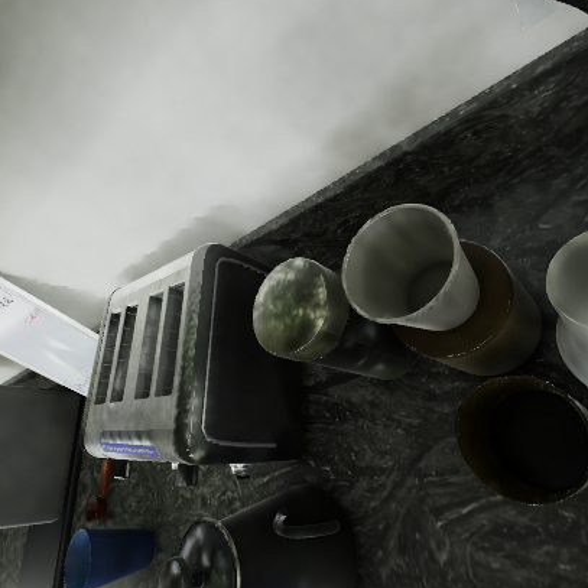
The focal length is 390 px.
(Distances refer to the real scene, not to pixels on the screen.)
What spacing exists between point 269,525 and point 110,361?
0.34m

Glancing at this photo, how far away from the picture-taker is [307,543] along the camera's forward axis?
0.40m

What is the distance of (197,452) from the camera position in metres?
0.39

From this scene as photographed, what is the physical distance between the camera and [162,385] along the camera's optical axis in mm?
457

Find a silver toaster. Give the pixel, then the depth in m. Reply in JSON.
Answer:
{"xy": [176, 374], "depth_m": 0.426}

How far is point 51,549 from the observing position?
2.803ft

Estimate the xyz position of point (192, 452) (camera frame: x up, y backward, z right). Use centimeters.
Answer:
(-16.1, -38.9, -10.3)

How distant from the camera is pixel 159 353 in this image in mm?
464

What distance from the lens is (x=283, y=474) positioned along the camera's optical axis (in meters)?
0.53

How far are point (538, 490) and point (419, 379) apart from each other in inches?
5.73

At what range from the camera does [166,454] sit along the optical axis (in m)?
0.41

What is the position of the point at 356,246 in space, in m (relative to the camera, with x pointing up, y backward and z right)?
(0.037, -0.302, 0.048)

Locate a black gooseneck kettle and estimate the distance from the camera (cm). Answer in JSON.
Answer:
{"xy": [301, 523], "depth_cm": 41.0}

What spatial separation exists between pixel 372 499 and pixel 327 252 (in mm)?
335

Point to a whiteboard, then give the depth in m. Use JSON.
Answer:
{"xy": [36, 347], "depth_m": 0.756}

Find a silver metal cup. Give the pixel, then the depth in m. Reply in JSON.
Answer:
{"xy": [442, 292], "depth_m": 0.241}

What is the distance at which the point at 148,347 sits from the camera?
0.51 meters

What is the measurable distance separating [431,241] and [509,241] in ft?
0.54

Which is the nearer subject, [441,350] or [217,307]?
[441,350]

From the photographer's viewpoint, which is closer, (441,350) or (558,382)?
(441,350)
